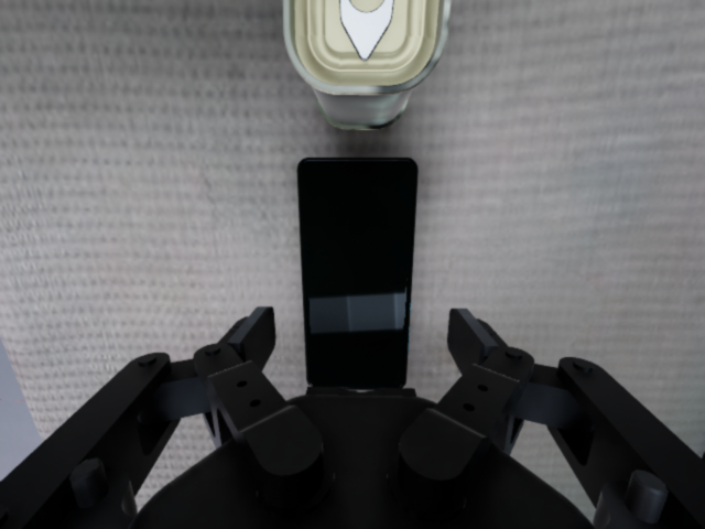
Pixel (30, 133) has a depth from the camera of 20.6 centimeters.
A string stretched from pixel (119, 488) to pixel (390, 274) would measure 15.8 centimeters.
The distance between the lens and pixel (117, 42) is 19.1 centimeters.
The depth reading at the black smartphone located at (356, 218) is 18.7 centimeters.
